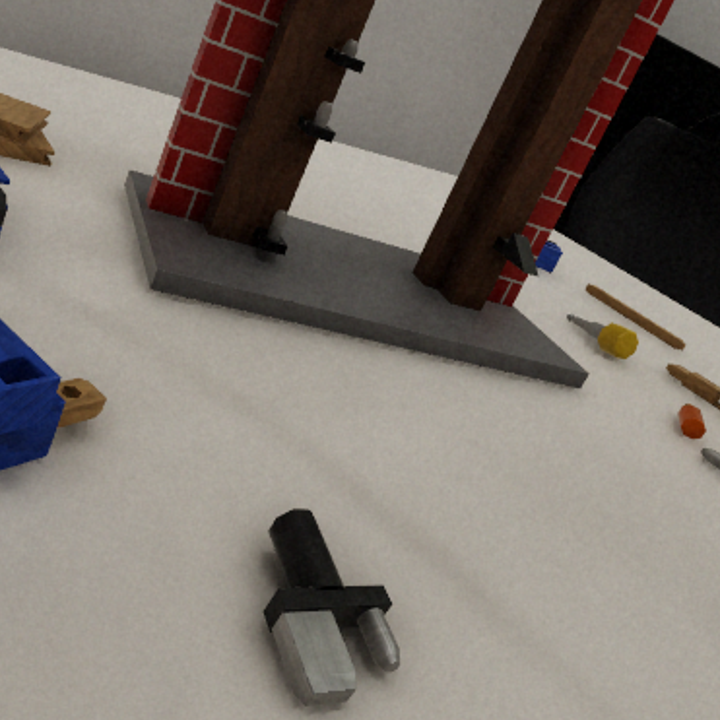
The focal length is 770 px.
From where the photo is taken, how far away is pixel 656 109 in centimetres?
114.0

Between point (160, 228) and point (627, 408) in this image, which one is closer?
point (160, 228)

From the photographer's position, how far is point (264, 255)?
13.39 inches

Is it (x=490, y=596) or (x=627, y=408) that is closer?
(x=490, y=596)

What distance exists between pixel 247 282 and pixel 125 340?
7.1cm

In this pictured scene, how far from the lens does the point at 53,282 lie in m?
0.256

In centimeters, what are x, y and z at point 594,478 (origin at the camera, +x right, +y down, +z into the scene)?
(8.5, 4.1, 31.1)

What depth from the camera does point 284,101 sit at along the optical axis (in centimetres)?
31.1

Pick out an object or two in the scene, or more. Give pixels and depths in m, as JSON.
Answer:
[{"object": "doorway", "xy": [198, 212], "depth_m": 0.338}]

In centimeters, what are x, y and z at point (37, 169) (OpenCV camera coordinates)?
(-15.4, -9.1, 34.2)

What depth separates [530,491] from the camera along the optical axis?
0.279m

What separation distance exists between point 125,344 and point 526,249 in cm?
20.5

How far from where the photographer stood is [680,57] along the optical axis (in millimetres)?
1102

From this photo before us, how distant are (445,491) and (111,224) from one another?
181 mm

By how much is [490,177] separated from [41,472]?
0.271 meters

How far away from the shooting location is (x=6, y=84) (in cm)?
44.9

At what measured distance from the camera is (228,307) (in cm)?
30.1
